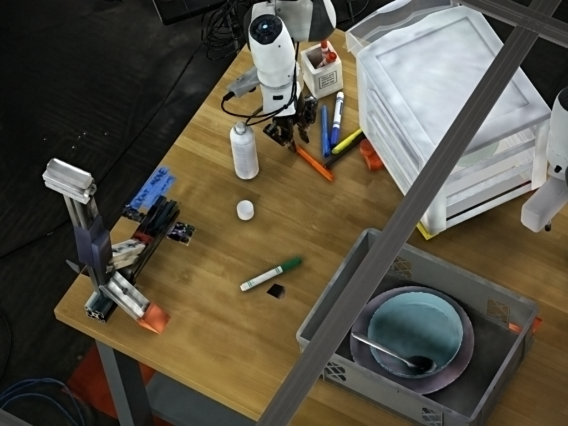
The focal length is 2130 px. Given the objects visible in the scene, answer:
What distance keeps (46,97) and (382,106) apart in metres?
1.537

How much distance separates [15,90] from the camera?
5626mm

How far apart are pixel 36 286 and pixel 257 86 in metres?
0.974

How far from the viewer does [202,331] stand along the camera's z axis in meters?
4.320

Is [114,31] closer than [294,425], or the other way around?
[294,425]

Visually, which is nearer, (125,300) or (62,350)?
(125,300)

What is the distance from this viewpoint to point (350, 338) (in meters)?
4.255

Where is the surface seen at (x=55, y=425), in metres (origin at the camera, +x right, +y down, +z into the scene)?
(-0.546, 0.507, 5.082)

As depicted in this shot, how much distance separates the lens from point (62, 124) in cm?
555.6

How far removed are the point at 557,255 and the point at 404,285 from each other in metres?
0.320

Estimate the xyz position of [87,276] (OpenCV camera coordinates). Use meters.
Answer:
(-0.406, 0.132, 4.409)

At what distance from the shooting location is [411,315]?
4.294 meters

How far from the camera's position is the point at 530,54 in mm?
5574

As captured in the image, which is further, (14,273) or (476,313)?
(14,273)

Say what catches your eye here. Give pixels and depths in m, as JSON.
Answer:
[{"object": "white spray can", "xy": [250, 168], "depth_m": 4.479}, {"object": "spoon", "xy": [412, 363], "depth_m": 4.233}]

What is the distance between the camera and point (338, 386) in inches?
166.37

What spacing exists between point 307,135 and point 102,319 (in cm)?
59.7

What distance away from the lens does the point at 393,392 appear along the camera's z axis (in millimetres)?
4124
